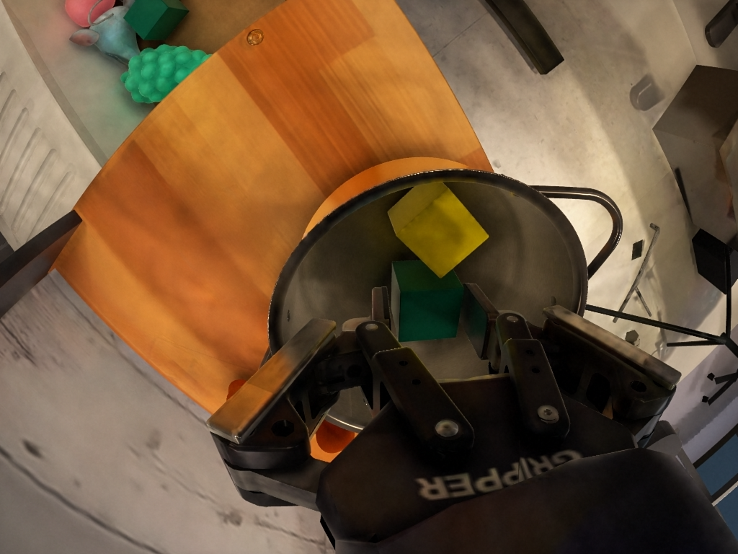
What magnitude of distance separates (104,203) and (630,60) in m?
1.063

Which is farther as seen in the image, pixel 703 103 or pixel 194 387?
pixel 703 103

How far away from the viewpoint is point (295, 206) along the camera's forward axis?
0.159 m

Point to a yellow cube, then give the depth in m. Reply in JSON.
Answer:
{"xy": [447, 231], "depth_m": 0.136}

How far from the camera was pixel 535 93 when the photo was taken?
638 millimetres

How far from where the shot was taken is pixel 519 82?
2.055ft

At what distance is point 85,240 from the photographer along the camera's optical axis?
155mm

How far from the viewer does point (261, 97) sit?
0.132 m

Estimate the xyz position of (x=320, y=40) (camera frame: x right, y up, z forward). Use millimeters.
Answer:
(-21, 101, 122)

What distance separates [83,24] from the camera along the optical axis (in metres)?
0.142

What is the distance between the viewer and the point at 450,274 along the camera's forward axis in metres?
0.161

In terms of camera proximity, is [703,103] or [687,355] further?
[687,355]

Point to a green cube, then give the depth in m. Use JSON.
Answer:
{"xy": [155, 19], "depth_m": 0.151}

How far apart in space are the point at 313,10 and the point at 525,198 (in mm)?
116

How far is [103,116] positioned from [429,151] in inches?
7.67

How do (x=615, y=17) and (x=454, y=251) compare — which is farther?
(x=615, y=17)

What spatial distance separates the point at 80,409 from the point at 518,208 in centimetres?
25.7

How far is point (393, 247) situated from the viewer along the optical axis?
17.2cm

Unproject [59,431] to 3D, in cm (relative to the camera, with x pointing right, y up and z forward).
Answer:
(-16.6, -8.3, 11.8)
